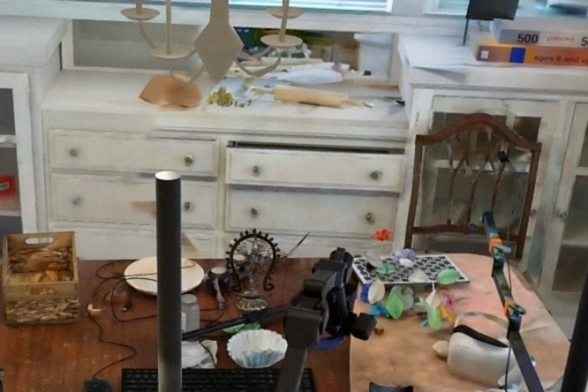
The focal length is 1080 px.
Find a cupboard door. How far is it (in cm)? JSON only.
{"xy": [9, 131], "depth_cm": 408.3}
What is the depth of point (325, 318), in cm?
219.2
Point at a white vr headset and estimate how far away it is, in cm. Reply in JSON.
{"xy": [490, 362], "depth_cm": 256.7}
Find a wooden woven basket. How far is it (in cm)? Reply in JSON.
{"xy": [17, 255], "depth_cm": 300.3}
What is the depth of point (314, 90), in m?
4.062
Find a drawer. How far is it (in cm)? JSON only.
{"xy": [71, 205], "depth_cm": 420.1}
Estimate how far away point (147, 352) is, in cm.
269.5
